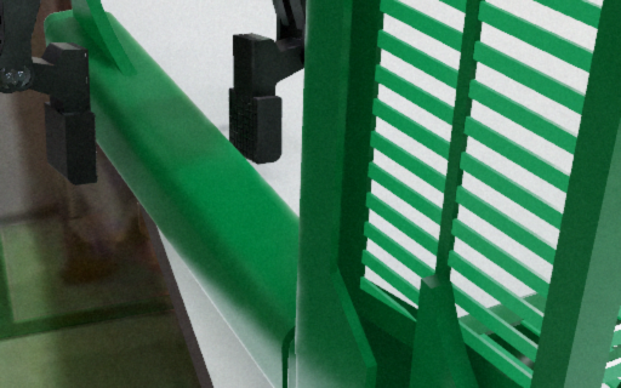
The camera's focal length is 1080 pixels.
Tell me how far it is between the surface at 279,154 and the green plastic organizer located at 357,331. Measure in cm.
11.8 centimeters
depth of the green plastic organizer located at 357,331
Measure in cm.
18.4 centimeters
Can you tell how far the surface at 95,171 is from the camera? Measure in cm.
27.1 centimeters
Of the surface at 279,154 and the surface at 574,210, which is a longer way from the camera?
the surface at 279,154
